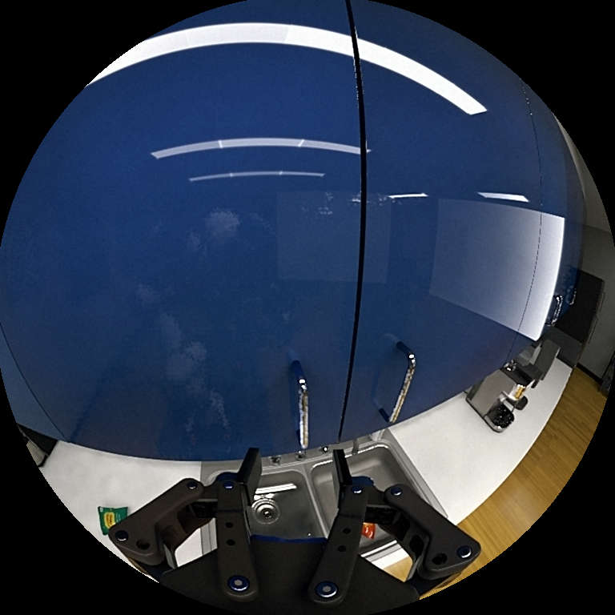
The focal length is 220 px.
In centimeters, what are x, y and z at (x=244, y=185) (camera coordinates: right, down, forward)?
(-4.1, -7.9, 12.0)

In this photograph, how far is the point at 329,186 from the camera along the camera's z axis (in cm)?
13.4

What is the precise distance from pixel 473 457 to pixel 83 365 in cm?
121.7

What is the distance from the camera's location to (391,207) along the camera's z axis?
15.1cm

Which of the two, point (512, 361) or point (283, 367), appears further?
point (512, 361)

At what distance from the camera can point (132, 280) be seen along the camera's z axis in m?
0.12

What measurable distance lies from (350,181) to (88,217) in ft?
0.66

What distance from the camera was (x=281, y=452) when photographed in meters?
0.23

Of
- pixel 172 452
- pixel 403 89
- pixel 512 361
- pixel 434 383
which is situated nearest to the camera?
pixel 403 89

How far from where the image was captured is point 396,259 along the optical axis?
16.9 cm

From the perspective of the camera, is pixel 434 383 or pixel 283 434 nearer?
pixel 283 434

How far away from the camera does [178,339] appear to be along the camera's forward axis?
0.479 ft

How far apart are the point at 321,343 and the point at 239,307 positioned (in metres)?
0.07

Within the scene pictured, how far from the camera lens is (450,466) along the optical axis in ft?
1.91

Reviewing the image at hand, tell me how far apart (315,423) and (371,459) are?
839mm

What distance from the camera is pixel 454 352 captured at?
249 mm

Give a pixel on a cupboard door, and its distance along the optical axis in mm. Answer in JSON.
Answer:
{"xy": [543, 283], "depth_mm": 313}

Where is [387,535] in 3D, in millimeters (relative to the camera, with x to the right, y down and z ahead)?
(300, 850, 438)
